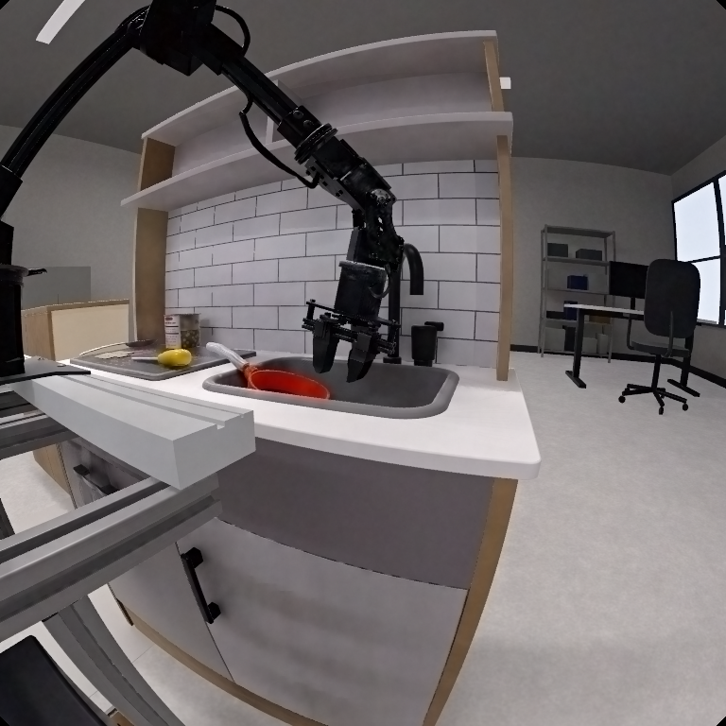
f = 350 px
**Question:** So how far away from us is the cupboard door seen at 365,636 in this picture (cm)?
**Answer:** 23.9cm, roughly.

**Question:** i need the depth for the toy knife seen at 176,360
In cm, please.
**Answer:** Looks like 36.2cm.

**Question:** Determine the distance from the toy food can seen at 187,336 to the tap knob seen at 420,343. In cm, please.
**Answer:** About 37.8cm.

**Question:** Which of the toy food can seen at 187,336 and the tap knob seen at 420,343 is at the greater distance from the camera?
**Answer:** The toy food can.

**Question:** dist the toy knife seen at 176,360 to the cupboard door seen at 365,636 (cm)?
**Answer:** Close to 34.7cm.

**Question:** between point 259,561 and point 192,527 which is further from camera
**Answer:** I think point 259,561.

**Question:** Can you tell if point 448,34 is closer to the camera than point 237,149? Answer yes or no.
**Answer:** yes

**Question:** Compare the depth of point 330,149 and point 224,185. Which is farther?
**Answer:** The farther one is point 224,185.

